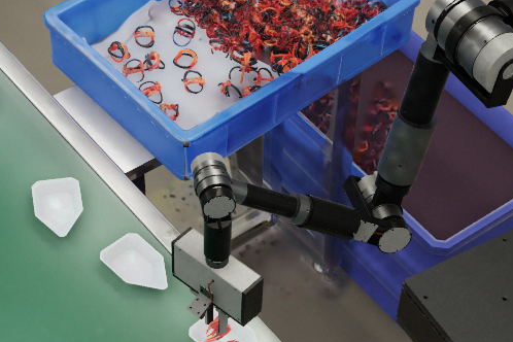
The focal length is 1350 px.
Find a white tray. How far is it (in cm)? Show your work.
Position in the image: (145, 272)
Endpoints: (123, 281), (153, 247)
Size in the image = √((153 - 123)² + (281 - 247)²) = 45 px
Real size ≈ 8.0 cm
Depth = focal length × real size / size in the image = 1350 × 8.0 / 45 = 240.0 cm
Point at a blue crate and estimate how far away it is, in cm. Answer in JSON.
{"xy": [365, 46], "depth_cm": 258.6}
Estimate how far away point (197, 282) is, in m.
2.123
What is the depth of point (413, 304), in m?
2.798
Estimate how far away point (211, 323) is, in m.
2.219
